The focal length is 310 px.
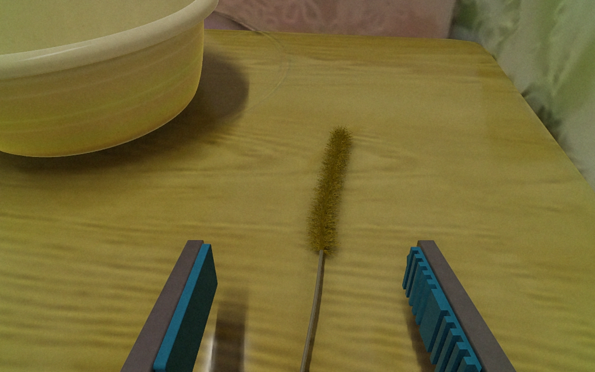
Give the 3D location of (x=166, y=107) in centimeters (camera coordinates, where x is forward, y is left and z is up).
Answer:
(22.7, 9.5, 5.6)

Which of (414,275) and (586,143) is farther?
(586,143)

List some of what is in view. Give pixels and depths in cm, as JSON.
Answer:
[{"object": "tube brush", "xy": [321, 236], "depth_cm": 15.9}]

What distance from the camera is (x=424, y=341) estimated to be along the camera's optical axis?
103 mm

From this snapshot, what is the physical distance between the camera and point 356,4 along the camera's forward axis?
368mm

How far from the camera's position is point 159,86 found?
0.208 metres

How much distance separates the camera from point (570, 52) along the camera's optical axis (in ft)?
0.804

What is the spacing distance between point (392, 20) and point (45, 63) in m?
0.358

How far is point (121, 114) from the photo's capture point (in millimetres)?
201

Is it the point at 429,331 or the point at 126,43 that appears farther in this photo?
the point at 126,43

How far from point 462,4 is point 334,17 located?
149 millimetres

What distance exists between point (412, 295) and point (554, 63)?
0.273 metres

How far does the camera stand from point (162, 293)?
95mm

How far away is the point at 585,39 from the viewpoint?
0.227 m

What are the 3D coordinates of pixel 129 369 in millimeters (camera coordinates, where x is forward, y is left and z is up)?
(75, 40, -44)

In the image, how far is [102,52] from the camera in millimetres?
158

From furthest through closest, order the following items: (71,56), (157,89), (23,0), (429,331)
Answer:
(23,0) → (157,89) → (71,56) → (429,331)

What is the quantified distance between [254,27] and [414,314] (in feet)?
1.275
